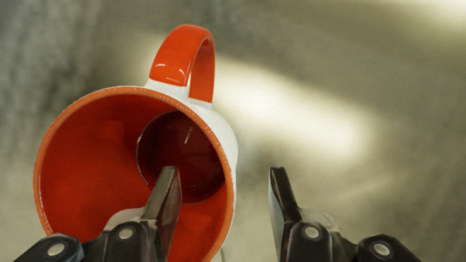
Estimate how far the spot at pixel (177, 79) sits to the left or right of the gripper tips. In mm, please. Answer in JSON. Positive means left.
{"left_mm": 20}
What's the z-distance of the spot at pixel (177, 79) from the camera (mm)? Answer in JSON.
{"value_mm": 121}
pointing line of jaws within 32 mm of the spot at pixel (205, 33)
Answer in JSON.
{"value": false}
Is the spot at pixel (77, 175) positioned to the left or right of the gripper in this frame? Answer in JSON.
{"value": "left"}
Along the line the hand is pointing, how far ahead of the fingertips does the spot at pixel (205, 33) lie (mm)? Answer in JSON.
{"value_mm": 37}
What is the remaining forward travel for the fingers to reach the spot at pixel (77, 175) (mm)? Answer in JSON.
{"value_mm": 10}
